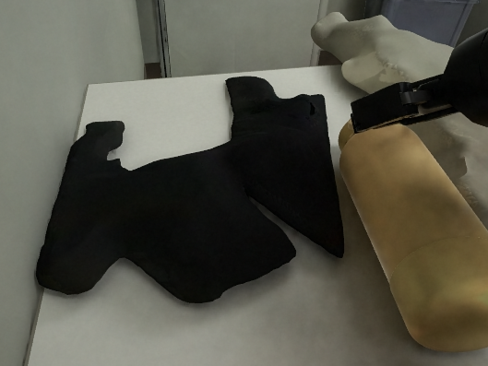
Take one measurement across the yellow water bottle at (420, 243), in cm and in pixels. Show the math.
Physical span ≈ 9.1 cm
Edge pixels: (383, 271), (471, 207)
Apparent span = sqrt((471 - 383)^2 + (271 - 207)^2) = 109 px
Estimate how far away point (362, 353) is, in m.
0.338
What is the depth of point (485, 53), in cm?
26.9
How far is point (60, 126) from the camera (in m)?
0.524
